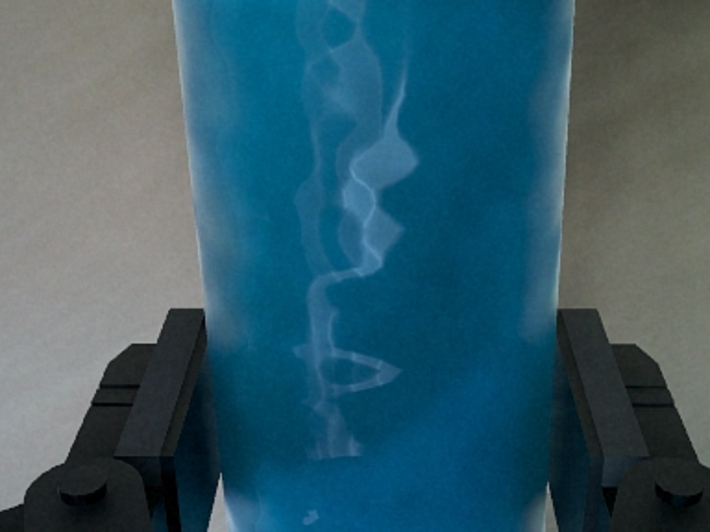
How much further from the camera does point (701,447) appear to be than point (12,8) in millimetres?
Answer:
41 mm
please estimate depth for point (224,338)
Report lengths in millimetres.
Answer:
133 mm
Could you estimate how far point (648,200) is from the camera in millimetres?
Answer:
224 mm
Is point (624,435) out past 210 mm from the camera? Answer yes or no.
Answer:
No
How far away from the viewer does point (587,145) sit in millimetres?
Answer:
219 mm
